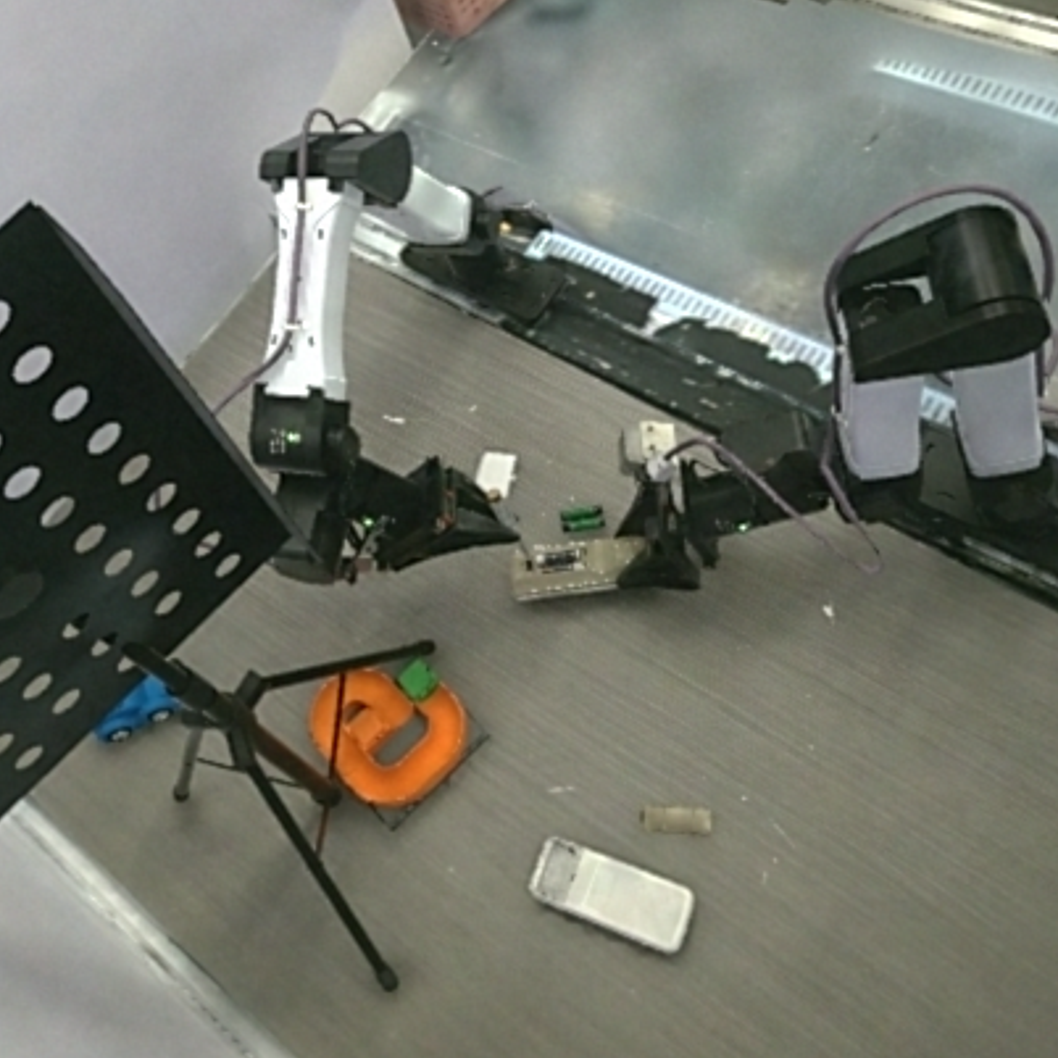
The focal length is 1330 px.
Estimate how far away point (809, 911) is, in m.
1.09
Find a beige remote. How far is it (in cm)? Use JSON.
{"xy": [604, 572], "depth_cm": 125.1}
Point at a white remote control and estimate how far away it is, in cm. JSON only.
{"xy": [611, 888], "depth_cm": 113.2}
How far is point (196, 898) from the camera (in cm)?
126.3
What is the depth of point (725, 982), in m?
1.08
